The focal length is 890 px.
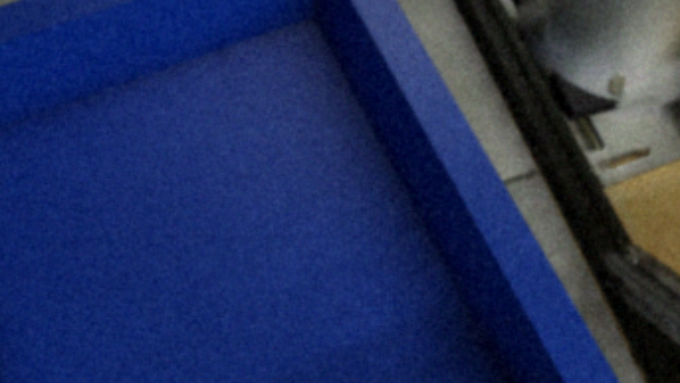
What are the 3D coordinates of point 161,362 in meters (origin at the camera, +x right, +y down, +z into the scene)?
(-0.089, 0.084, 0.455)

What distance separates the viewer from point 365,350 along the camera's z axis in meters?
0.464

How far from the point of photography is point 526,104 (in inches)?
20.05

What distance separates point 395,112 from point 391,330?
113 millimetres

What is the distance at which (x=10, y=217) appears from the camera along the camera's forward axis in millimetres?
479

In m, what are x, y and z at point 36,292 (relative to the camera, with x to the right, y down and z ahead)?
(-0.156, 0.051, 0.464)

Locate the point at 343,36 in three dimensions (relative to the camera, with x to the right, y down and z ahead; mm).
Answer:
(2, -87, 496)

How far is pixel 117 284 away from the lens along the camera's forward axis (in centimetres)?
46.8

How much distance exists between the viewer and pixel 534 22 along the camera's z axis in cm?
52.7

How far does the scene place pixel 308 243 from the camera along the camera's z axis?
0.484 meters

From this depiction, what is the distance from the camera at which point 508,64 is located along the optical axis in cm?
51.9

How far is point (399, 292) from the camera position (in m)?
0.476

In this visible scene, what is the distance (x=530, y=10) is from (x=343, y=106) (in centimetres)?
12.8

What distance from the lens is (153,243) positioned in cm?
47.8
